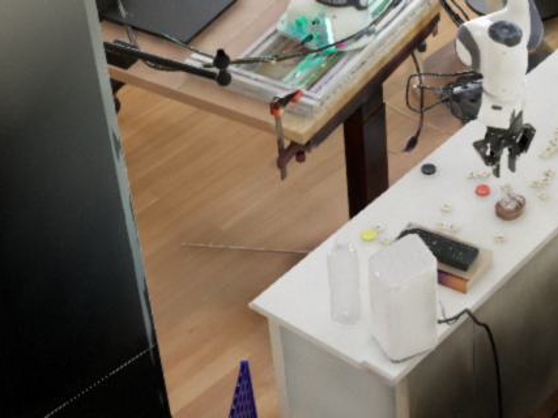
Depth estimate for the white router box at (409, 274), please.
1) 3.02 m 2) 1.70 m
1) 3.02 m
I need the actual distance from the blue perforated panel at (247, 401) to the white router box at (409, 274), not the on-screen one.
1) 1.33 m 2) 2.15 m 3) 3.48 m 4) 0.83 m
4) 0.83 m
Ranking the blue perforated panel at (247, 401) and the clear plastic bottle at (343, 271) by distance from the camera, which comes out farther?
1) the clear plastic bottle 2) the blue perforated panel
2) the blue perforated panel
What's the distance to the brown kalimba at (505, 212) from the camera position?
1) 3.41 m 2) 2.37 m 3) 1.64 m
1) 3.41 m
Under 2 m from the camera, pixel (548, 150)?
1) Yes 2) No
2) No
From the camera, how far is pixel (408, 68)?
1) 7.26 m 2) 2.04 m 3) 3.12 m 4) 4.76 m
4) 4.76 m
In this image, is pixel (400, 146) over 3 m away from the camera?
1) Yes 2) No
1) Yes
